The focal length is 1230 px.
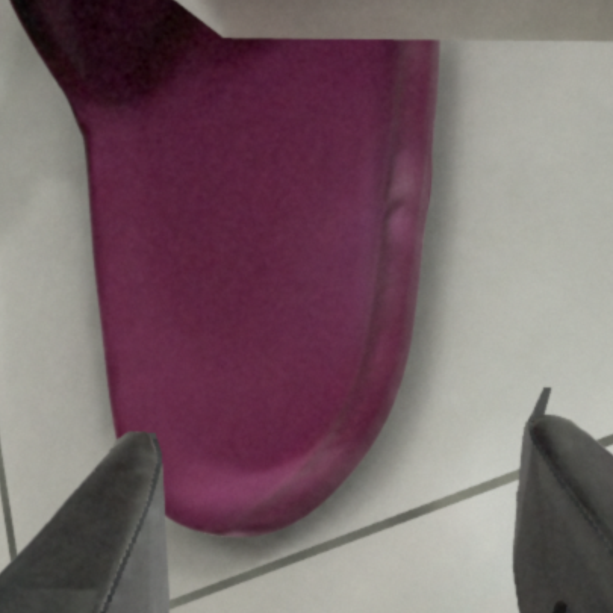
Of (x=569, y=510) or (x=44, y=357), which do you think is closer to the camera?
(x=569, y=510)

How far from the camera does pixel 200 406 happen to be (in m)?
0.28

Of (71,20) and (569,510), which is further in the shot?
(71,20)

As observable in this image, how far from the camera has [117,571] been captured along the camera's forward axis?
0.284 feet

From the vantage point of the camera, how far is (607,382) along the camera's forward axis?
26.0 cm

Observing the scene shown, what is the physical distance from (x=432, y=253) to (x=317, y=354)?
3.9cm

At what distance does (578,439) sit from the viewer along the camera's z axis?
0.11 m

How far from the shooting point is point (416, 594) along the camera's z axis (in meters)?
0.26

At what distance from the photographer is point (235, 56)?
30.9cm

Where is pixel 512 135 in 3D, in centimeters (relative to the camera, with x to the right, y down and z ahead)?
(4.8, -4.0, 29.0)

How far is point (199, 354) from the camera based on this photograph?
28.3 cm

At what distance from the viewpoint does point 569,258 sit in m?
0.27

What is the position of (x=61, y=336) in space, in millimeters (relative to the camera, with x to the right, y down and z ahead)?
(-64, 8, 322)

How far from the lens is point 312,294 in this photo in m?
0.28

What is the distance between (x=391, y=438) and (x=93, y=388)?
8.3cm

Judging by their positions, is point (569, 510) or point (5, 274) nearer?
point (569, 510)

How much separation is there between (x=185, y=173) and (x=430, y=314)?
2.78 inches

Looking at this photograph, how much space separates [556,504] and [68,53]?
0.24 metres

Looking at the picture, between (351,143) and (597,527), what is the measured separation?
0.20 meters

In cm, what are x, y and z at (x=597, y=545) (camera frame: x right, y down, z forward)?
(2.2, 1.8, 9.1)
